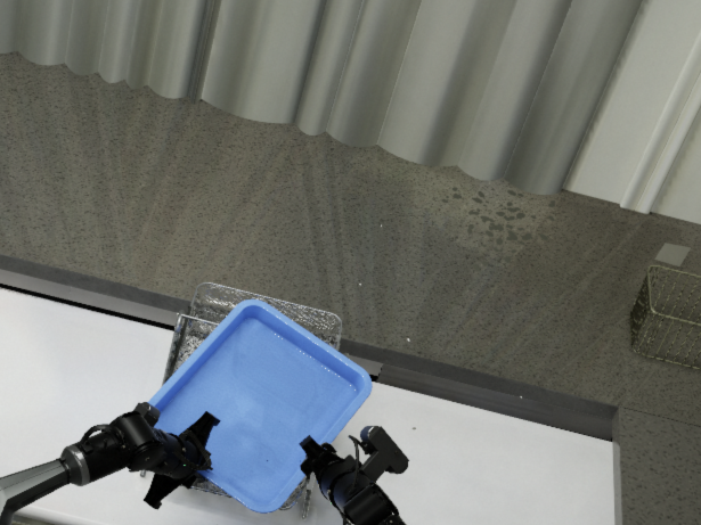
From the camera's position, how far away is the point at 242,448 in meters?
2.34

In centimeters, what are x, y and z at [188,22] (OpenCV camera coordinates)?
(-32.7, -48.5, 312.0)

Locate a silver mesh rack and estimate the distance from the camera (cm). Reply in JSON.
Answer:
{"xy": [178, 350], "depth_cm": 258.8}

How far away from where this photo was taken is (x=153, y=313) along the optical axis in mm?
2868

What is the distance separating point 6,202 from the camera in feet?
9.50

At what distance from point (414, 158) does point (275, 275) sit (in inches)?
20.03

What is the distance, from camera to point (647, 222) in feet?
10.88

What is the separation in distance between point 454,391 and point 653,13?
833 millimetres

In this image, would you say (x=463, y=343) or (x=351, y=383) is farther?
(x=463, y=343)

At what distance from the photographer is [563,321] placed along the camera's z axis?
3.02m

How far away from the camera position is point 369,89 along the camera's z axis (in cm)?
317.1

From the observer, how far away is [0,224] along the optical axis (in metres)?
2.85

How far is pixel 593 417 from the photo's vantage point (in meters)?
2.95

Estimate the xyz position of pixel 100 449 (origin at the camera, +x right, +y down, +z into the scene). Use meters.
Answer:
(-0.329, 0.247, 2.030)

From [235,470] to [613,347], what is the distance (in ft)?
3.21

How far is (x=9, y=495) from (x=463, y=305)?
4.033 feet

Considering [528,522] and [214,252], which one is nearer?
[528,522]

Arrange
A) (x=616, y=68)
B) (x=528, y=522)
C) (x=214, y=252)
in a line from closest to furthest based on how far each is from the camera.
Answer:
(x=528, y=522) < (x=214, y=252) < (x=616, y=68)
